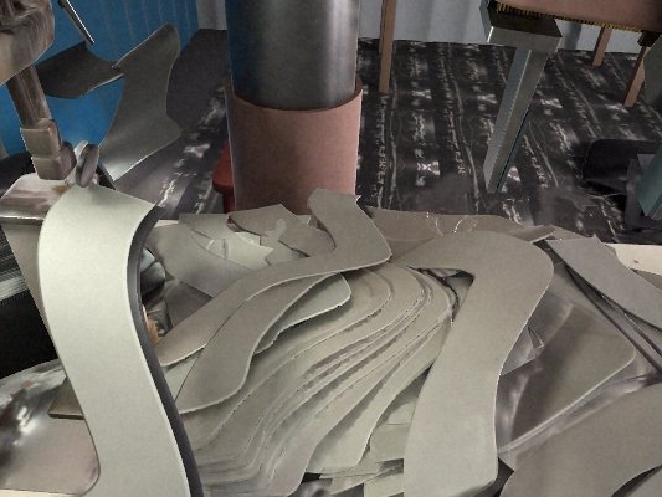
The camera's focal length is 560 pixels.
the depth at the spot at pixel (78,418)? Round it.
41 cm

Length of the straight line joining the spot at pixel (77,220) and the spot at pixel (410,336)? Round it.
21 cm

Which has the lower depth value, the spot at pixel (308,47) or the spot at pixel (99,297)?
the spot at pixel (99,297)

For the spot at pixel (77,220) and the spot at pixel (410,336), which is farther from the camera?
the spot at pixel (410,336)

